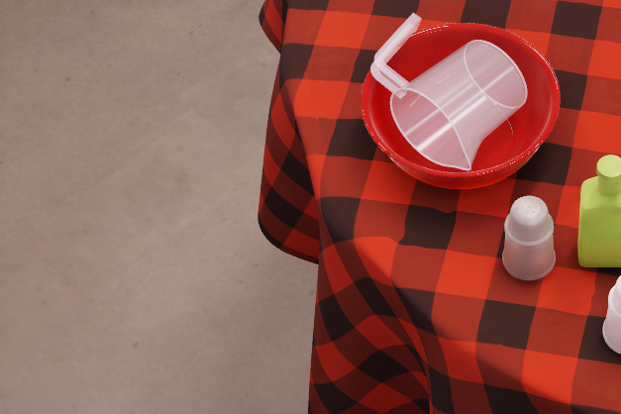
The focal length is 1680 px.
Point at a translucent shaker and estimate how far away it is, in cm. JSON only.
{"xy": [534, 239], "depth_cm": 130.2}
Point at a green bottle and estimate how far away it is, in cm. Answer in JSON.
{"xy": [606, 219], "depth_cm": 128.7}
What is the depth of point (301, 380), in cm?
214.8
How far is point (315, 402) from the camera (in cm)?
161.6
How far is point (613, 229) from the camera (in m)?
1.30
